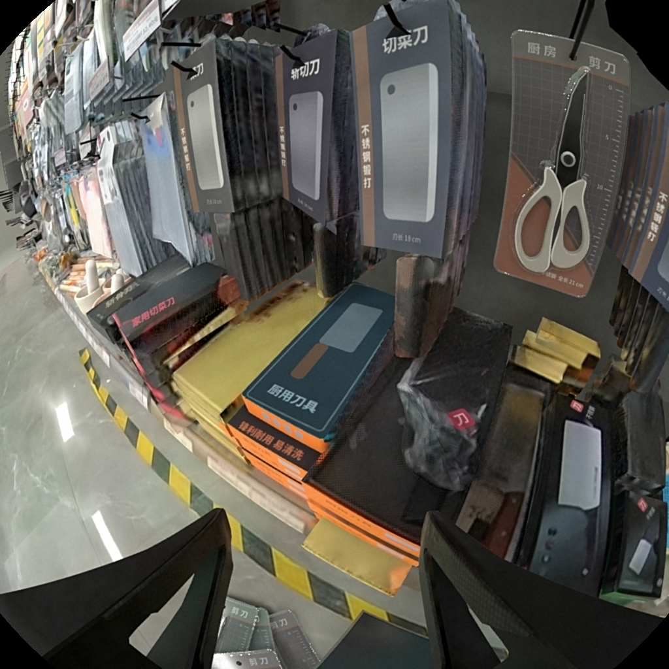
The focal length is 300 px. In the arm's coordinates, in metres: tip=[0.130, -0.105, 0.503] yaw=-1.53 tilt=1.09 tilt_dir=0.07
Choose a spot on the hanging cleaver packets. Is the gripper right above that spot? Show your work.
Hanging cleaver packets: pixel (319, 106)
Where the gripper would land: (349, 585)
Error right in the picture ~ -0.002 m
Error up in the picture ~ 0.295 m
Picture right, in the arm's axes = (cos(yaw), sin(yaw)) = (cos(-1.53), sin(-1.53)) = (0.041, -0.999)
Picture up, in the arm's axes = (-sin(yaw), cos(yaw)) = (0.999, 0.041)
Move = error right * picture right + error up * picture up = -0.002 * (0.041, -0.999) + 0.295 * (0.999, 0.041) = (0.295, 0.014) m
Target = tip + move = (0.130, -0.105) + (0.295, 0.014) = (0.425, -0.091) m
Length of the move = sqrt(0.295**2 + 0.014**2) = 0.295 m
Lined up (within 0.02 m)? 0.295 >= 0.02, so no
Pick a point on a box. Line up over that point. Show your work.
Box: pixel (573, 438)
Where the gripper would land: (349, 585)
Error right in the picture ~ 0.312 m
Error up in the picture ~ 0.116 m
Picture right, in the arm's axes = (cos(yaw), sin(yaw)) = (cos(-1.53), sin(-1.53)) = (0.041, -0.999)
Picture up, in the arm's axes = (-sin(yaw), cos(yaw)) = (0.999, 0.041)
Move = error right * picture right + error up * picture up = 0.312 * (0.041, -0.999) + 0.116 * (0.999, 0.041) = (0.129, -0.307) m
Target = tip + move = (0.130, -0.105) + (0.129, -0.307) = (0.259, -0.412) m
Length of the move = sqrt(0.129**2 + (-0.307)**2) = 0.333 m
Lined up already (within 0.02 m)? 0.333 >= 0.02, so no
